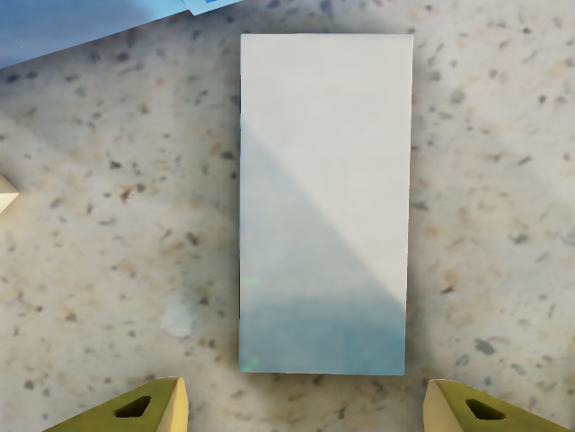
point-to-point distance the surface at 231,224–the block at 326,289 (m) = 0.03
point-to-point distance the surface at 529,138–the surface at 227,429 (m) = 0.10
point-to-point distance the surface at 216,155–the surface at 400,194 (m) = 0.05
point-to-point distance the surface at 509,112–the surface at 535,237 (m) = 0.03
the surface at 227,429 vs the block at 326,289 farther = surface at 227,429
